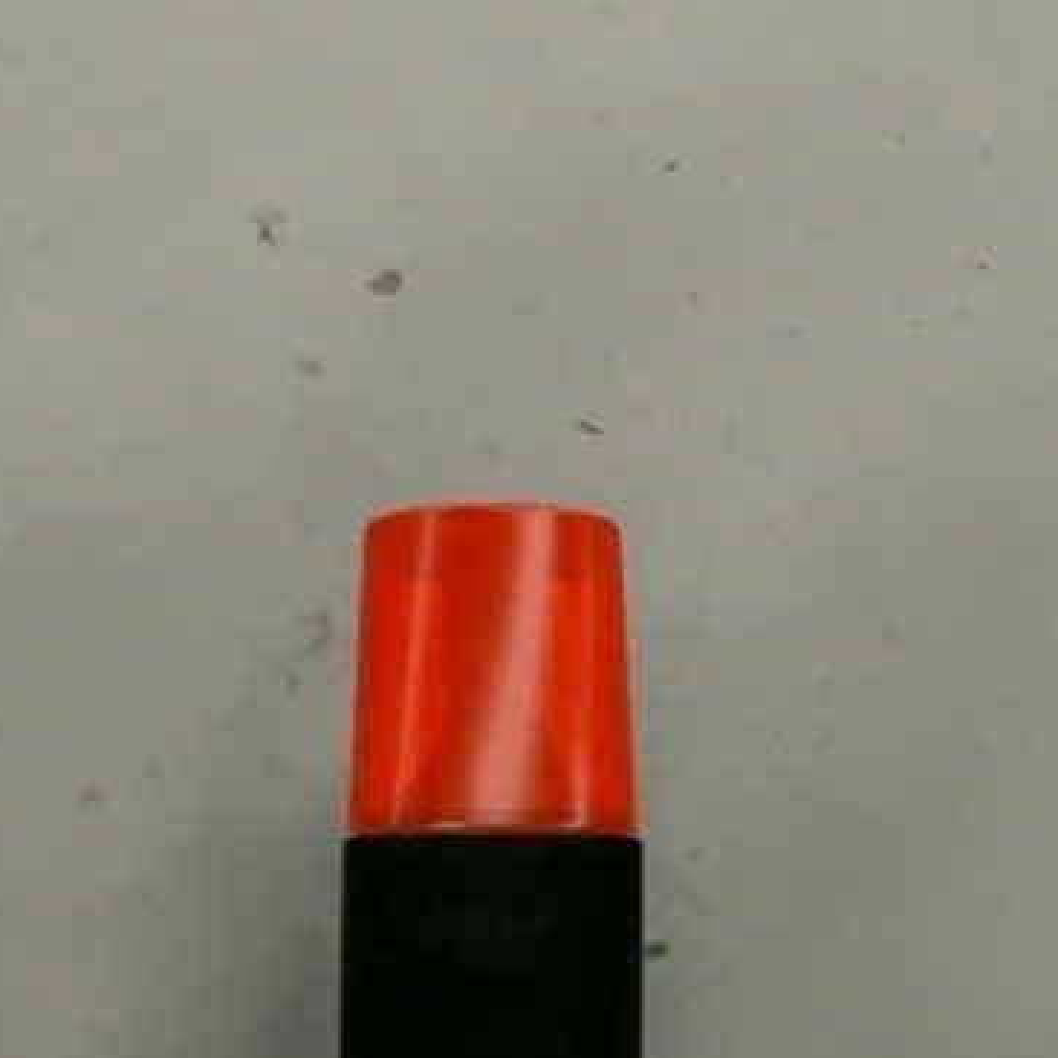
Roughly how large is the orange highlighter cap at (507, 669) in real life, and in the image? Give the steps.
True size ≈ 2.6 cm
Opposite edges: (355, 669), (630, 669)
Size in the image = 630 − 355 = 275 px
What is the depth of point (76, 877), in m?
0.142
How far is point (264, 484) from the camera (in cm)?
18.0
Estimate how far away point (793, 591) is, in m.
0.178
